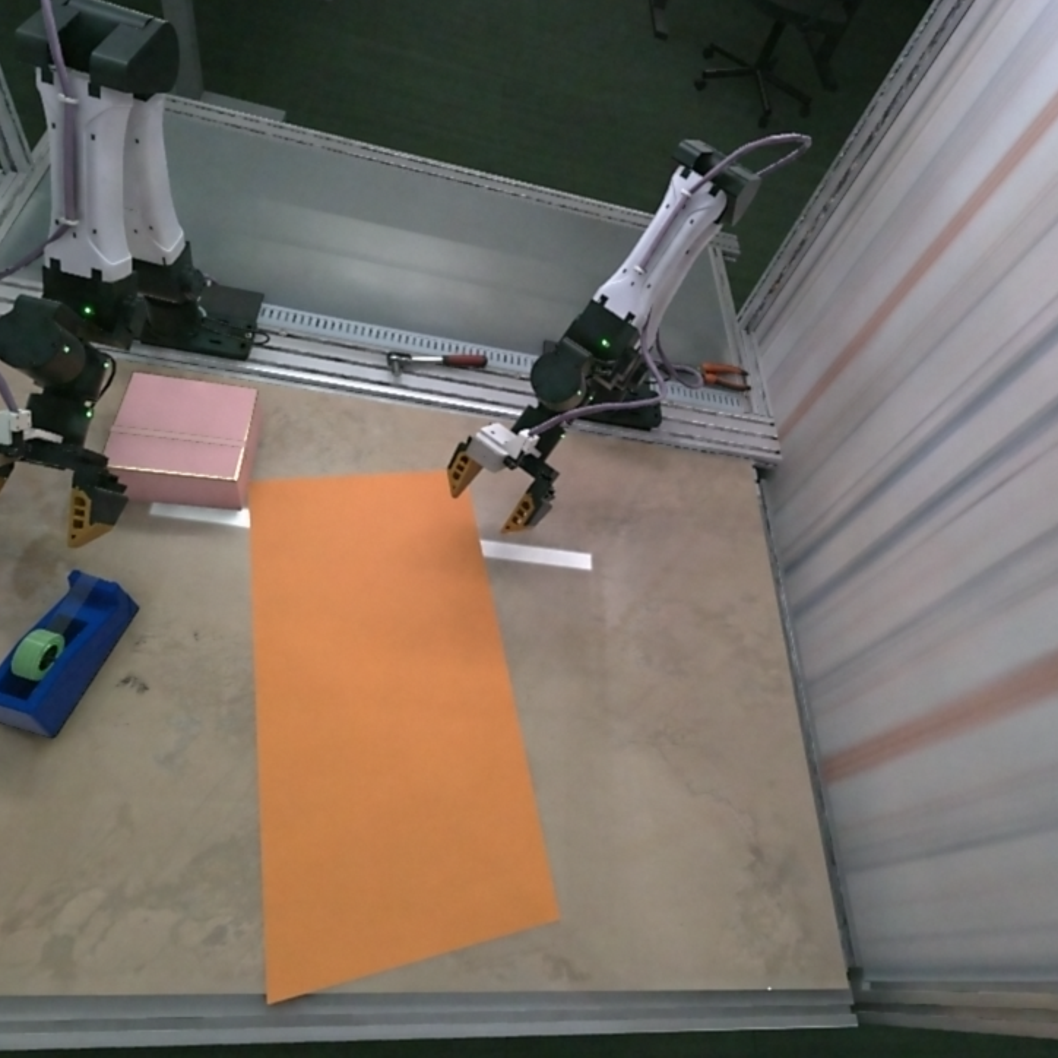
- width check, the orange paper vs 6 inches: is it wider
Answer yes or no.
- Yes
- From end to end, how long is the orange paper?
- The overall length of the orange paper works out to 21.9 inches.
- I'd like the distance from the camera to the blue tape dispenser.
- Relative to the camera, the blue tape dispenser sits at a depth of 27.2 inches.
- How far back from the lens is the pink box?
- As far as I can tell, the pink box is 33.1 inches from the camera.
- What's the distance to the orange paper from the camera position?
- Measured from the camera, the orange paper is 31.5 inches away.
